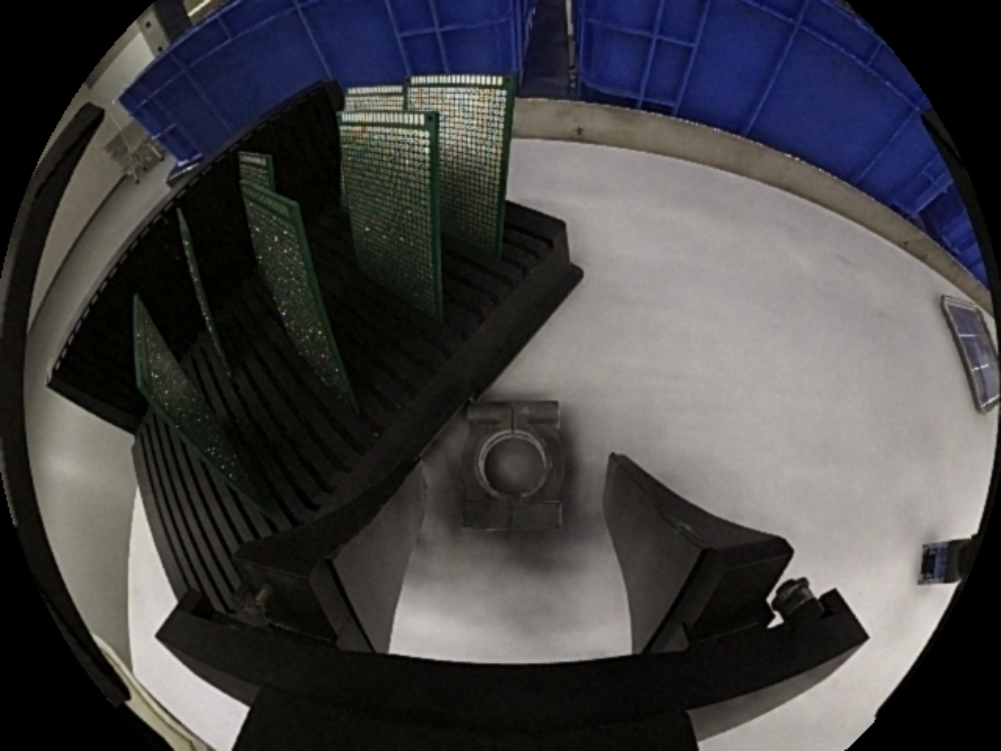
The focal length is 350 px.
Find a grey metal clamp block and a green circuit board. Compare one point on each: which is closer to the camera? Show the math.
Grey metal clamp block: pixel (537, 420), depth ~ 13.6 cm
Green circuit board: pixel (409, 213), depth ~ 10.8 cm
Compare the depths: 10.8 < 13.6
Closer to the camera: green circuit board
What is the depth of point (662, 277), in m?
0.176
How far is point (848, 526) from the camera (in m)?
0.111
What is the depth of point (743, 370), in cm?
15.2
